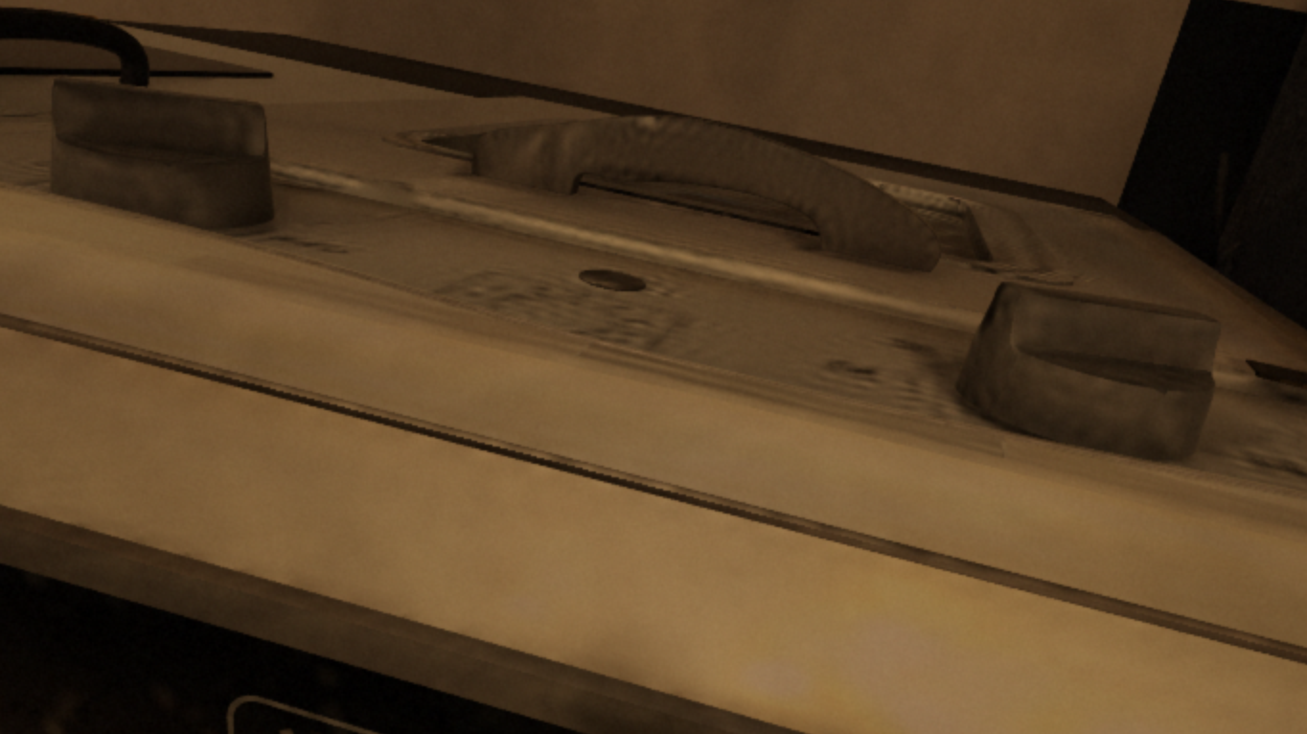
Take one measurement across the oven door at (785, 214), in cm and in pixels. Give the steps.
True span ≈ 32.2 cm
Edges: (286, 103), (1270, 323)
Span in pixels = √((1270 − 286)² + (323 − 103)²) = 1008 px
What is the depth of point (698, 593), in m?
0.134
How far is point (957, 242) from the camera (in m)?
0.360
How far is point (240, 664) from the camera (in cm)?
15.2
